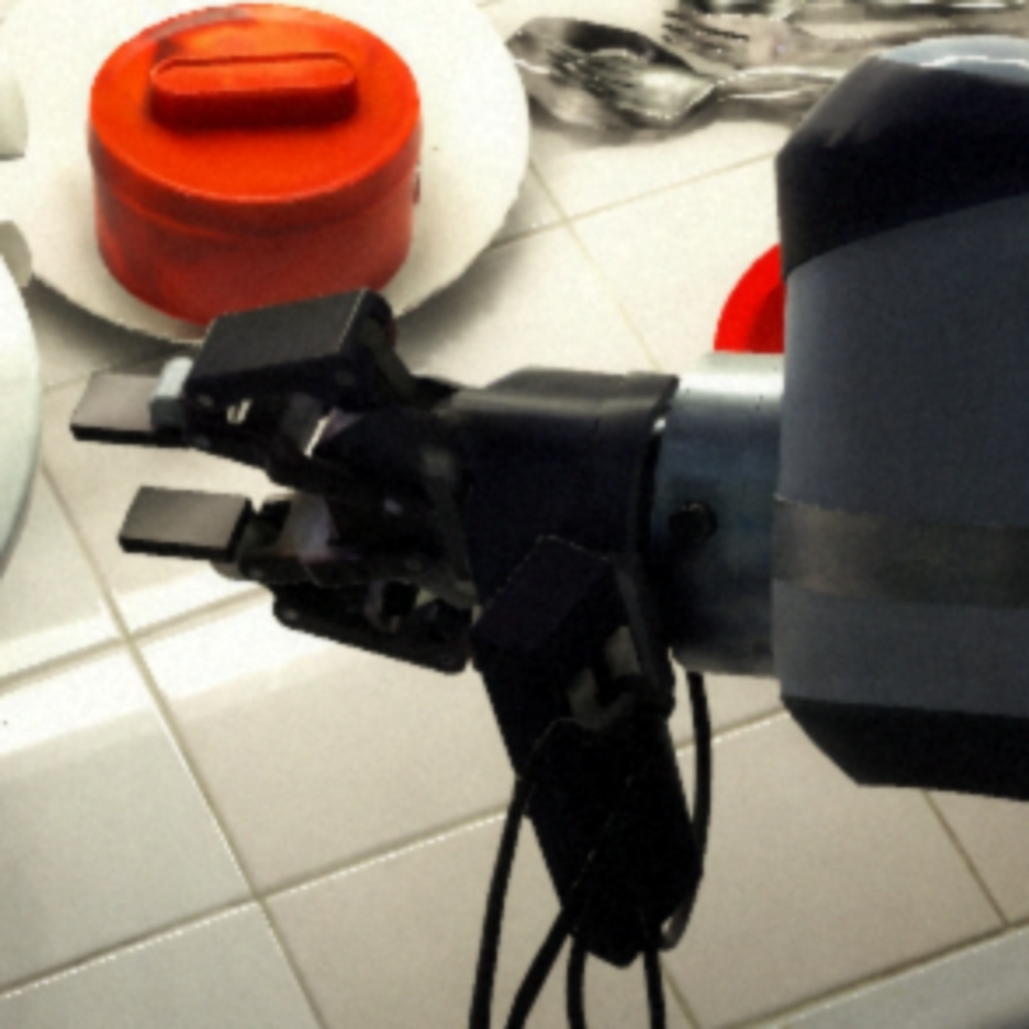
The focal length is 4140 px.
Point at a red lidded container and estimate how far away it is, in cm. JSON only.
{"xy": [201, 162], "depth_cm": 146.6}
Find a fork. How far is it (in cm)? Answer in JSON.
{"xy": [666, 85], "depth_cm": 157.5}
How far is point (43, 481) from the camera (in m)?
1.48
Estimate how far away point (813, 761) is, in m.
1.40
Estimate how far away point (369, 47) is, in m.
1.51
